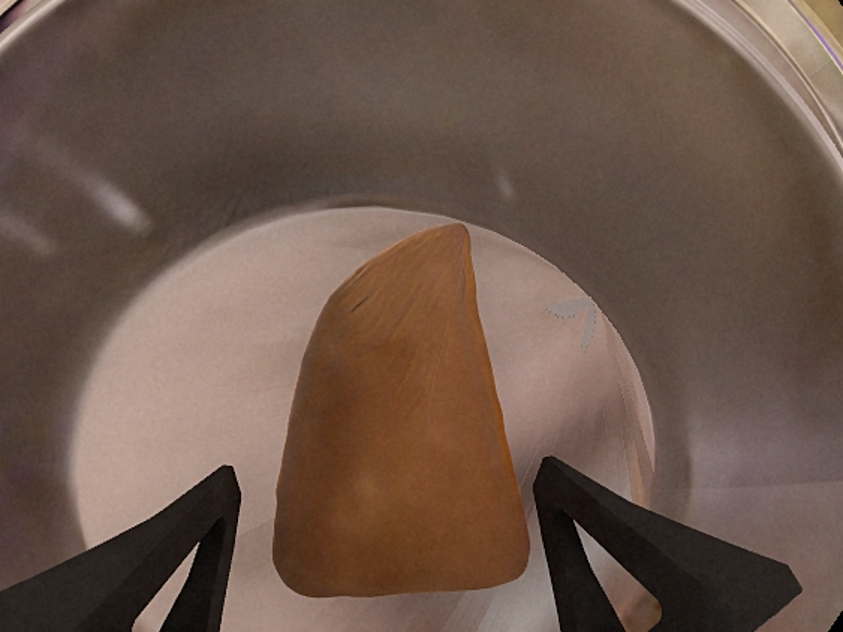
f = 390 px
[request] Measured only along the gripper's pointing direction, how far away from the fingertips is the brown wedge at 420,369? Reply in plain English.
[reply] For the fingertips to be even with the brown wedge, the arm must advance 0.5 cm.
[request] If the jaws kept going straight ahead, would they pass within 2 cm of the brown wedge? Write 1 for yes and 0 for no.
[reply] 0
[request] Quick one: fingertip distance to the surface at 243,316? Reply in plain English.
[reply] The surface at 243,316 lies roughly 6.8 cm from the fingertips.
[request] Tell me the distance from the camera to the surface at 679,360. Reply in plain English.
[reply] The estimated depth of the surface at 679,360 from the camera is 10.2 cm.
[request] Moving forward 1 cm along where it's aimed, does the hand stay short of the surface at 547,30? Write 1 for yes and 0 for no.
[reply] 1
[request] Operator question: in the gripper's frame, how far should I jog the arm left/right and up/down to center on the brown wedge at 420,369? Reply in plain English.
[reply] Aligning the claw with the brown wedge at 420,369 in the gripper frame takes 0.7 cm right and 3.6 cm up.
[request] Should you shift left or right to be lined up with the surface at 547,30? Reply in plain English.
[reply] With the gripper as reference, the surface at 547,30 sits to the right.
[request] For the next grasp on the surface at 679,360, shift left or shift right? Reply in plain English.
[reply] In this image, the surface at 679,360 sits on the gripper's right.
